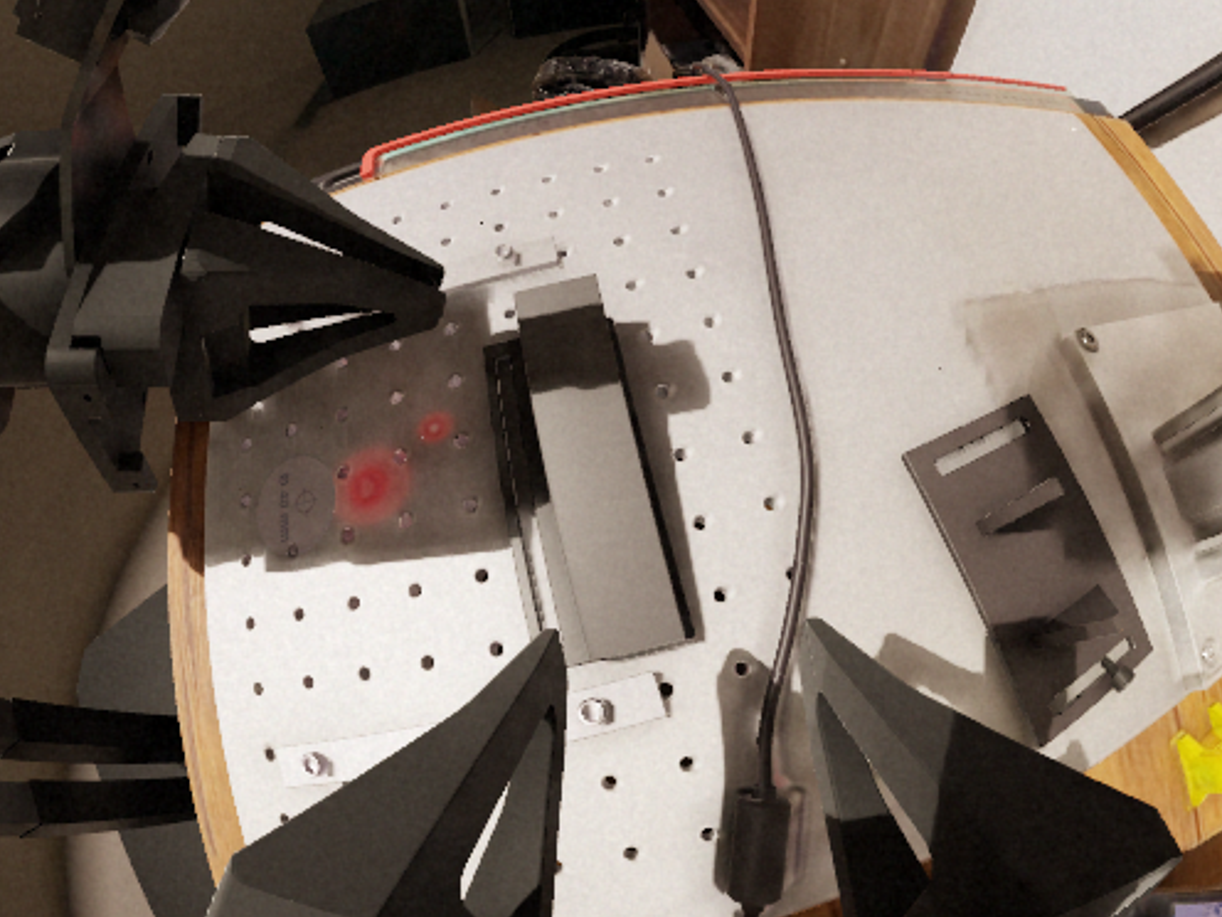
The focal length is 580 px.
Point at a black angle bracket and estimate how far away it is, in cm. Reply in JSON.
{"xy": [577, 442], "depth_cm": 17.5}
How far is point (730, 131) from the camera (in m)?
0.265
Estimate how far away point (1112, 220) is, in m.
0.266
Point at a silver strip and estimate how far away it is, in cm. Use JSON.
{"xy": [533, 257], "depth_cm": 22.4}
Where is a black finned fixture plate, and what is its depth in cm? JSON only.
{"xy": [1055, 541], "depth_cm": 18.8}
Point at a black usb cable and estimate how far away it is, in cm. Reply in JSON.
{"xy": [752, 831], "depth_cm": 14.0}
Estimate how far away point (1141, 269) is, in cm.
25.2
